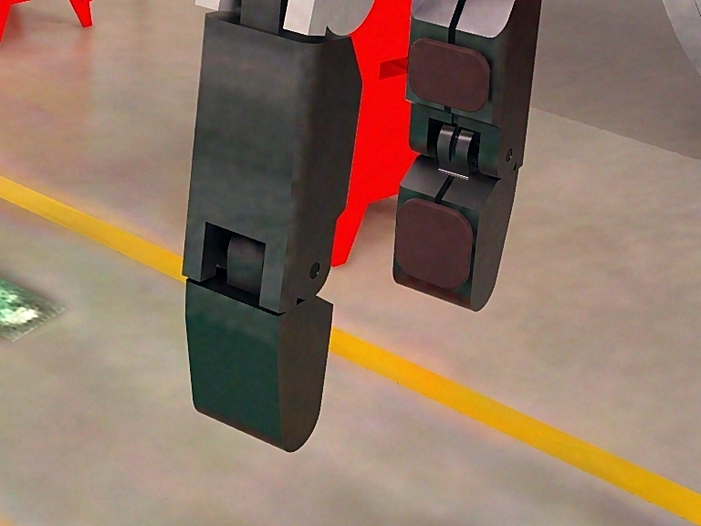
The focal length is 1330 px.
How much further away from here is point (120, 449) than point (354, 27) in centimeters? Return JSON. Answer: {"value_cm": 158.6}
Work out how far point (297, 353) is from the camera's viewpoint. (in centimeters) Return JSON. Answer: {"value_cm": 38.1}
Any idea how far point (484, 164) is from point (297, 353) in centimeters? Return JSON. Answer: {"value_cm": 11.8}
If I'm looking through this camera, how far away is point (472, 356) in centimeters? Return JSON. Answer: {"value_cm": 224.8}
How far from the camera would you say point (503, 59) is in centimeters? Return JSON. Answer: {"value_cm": 43.6}
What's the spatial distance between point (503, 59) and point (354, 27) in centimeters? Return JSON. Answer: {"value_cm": 10.0}
